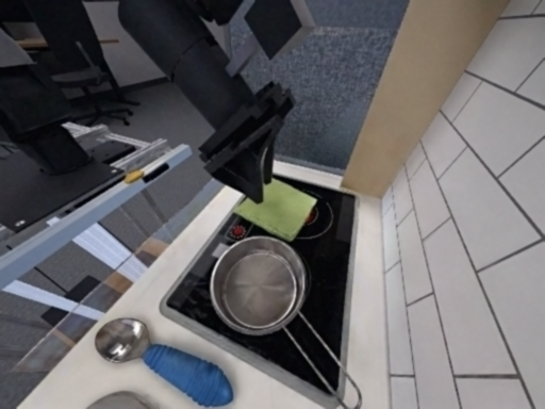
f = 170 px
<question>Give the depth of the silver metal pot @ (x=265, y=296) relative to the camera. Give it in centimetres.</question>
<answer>around 18.9 centimetres</answer>
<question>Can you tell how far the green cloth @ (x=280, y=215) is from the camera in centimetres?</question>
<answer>around 26.0 centimetres</answer>
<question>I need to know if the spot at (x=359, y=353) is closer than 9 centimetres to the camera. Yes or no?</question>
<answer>no</answer>
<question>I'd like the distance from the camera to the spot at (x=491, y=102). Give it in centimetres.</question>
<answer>around 13.2 centimetres</answer>
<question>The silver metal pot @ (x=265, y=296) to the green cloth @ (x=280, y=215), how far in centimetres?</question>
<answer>around 11.1 centimetres</answer>
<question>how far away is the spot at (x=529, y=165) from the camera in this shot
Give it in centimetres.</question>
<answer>around 9.4 centimetres</answer>
